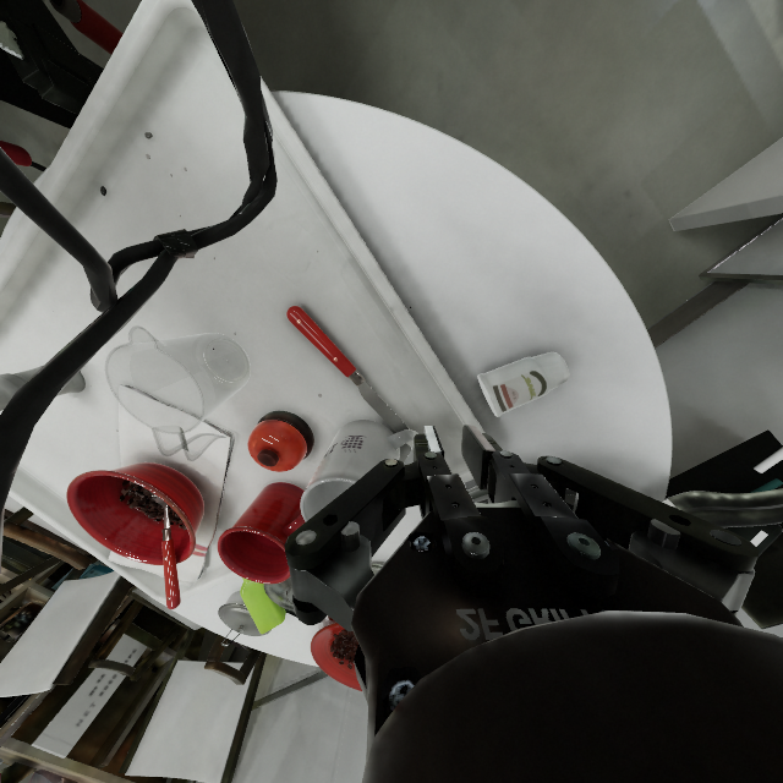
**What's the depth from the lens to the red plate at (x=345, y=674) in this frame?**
53.8 centimetres

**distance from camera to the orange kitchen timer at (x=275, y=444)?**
28.5 centimetres

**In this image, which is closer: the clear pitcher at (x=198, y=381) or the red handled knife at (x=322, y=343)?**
the clear pitcher

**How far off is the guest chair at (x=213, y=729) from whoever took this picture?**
105.3 centimetres

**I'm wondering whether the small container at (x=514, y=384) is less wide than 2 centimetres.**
no

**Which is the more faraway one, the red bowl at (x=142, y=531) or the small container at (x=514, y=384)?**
the red bowl

